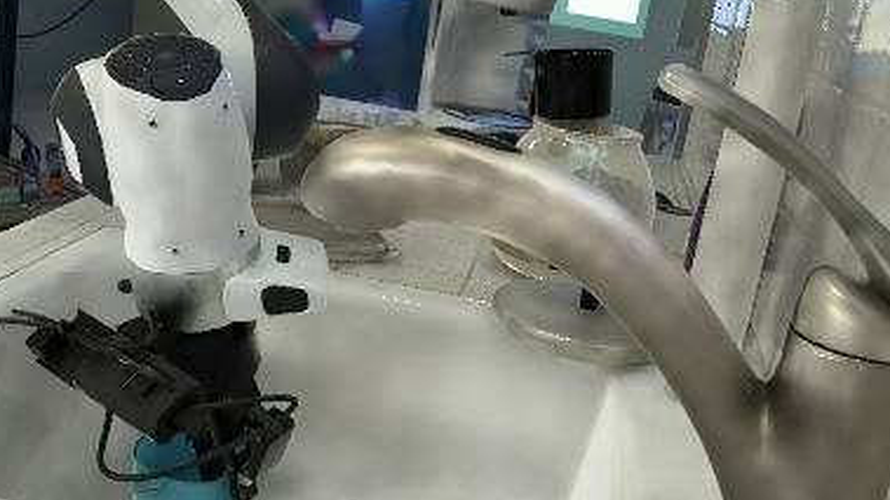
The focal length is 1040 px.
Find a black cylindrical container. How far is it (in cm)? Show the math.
Location: (578, 83)
Edges: (560, 49), (560, 119)
Size in pixels = 119 - 49 = 70 px
Real size ~ 6.3 cm
Distance from the camera = focal length * real size / size in pixels = 1040 * 6.3 / 70 = 93.6 cm
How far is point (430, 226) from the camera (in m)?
1.083
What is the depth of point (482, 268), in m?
0.968
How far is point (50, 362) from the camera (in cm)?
68.9
